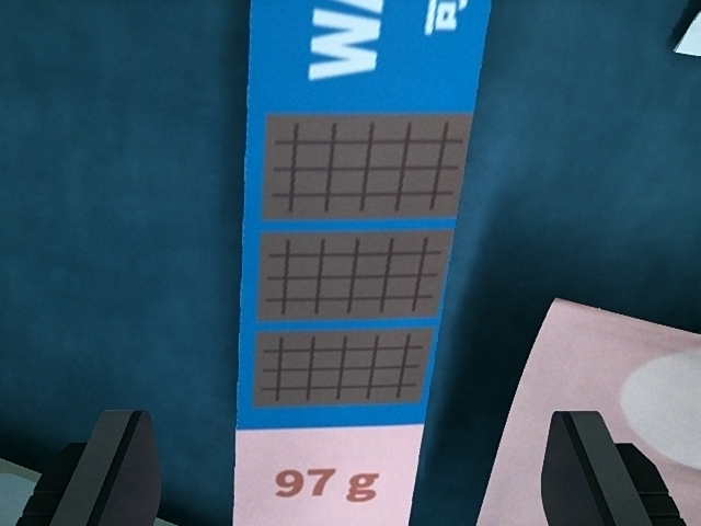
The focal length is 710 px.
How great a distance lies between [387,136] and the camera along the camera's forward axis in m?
0.155

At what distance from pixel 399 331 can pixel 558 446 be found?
0.068 metres

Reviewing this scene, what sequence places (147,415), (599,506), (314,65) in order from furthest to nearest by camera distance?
(314,65) > (147,415) > (599,506)

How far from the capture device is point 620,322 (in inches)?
7.18

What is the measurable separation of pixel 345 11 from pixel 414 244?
5.6 cm

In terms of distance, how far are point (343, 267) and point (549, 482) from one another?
0.069 m

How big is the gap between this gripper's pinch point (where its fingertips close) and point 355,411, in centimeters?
6.8

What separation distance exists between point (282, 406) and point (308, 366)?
0.015 metres

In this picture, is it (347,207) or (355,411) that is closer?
(347,207)

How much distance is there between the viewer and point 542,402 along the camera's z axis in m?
0.190

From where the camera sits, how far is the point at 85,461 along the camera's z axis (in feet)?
0.355

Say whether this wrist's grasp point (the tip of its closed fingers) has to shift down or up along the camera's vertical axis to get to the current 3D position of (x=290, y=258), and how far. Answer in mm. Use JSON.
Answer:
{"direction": "up", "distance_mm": 34}

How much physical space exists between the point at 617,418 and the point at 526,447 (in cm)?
2.7

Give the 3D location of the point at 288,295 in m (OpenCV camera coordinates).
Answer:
(-0.015, 0.008, 0.173)

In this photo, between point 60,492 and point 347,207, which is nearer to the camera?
point 60,492

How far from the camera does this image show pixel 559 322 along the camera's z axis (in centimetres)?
18.2

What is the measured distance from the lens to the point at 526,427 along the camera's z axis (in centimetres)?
19.5

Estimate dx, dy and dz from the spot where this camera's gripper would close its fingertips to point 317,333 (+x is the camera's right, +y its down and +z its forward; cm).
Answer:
(-0.8, -1.5, 5.4)

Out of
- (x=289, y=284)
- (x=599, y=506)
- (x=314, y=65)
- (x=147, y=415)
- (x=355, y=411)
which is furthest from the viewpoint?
(x=355, y=411)

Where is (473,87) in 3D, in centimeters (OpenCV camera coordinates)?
(2.6, -3.7, 15.1)

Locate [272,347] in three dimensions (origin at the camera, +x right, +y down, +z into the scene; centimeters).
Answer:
(-2.0, 2.2, 18.1)

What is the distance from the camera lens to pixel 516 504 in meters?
0.206

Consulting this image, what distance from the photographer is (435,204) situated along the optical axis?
0.164 meters

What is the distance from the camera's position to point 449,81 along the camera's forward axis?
0.150 metres

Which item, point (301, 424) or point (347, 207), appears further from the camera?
point (301, 424)

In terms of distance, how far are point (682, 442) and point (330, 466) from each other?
3.69 inches

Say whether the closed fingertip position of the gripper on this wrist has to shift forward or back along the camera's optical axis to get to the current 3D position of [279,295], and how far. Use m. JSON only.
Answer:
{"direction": "forward", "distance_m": 0.047}
